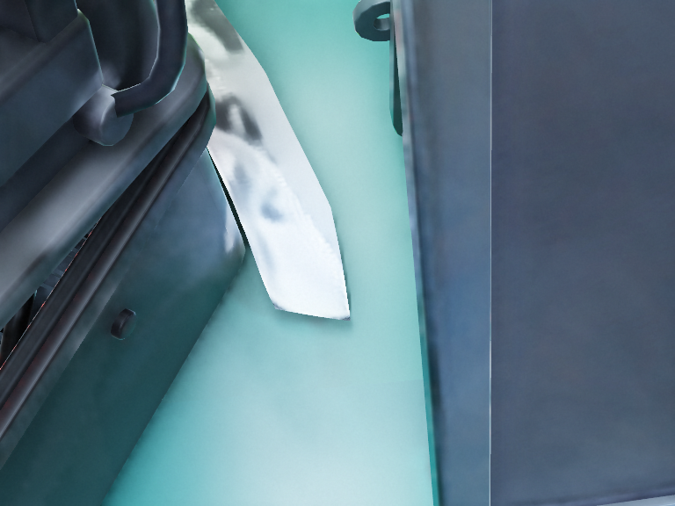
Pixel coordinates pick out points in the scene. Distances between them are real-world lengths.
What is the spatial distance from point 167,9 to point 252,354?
0.388 ft

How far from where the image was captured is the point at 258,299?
0.206m

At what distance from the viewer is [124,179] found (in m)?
0.119

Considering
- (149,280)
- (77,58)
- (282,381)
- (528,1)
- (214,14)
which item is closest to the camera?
(528,1)

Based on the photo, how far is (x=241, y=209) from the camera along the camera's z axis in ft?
0.666

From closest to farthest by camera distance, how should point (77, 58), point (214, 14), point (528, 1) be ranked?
point (528, 1) < point (77, 58) < point (214, 14)

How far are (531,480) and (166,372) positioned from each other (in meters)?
0.093

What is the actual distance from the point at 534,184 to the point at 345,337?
11.5cm

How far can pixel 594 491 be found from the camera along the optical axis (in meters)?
0.135

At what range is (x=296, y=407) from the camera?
7.70 inches

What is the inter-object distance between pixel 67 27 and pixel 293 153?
0.391ft

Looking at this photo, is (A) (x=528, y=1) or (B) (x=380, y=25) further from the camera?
(B) (x=380, y=25)

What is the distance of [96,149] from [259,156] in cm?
9.6

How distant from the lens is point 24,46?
0.093 meters

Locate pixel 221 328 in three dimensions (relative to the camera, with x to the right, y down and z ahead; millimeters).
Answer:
(-30, 20, 204)

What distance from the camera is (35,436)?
139 millimetres

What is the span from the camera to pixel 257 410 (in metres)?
0.196

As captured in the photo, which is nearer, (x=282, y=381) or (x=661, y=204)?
(x=661, y=204)

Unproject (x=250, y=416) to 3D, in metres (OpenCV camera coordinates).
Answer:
(-0.022, 0.041, 0.195)

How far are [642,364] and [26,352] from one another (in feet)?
0.308

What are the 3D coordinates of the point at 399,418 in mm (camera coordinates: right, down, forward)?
(15, 41, 193)

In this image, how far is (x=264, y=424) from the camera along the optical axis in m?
0.195
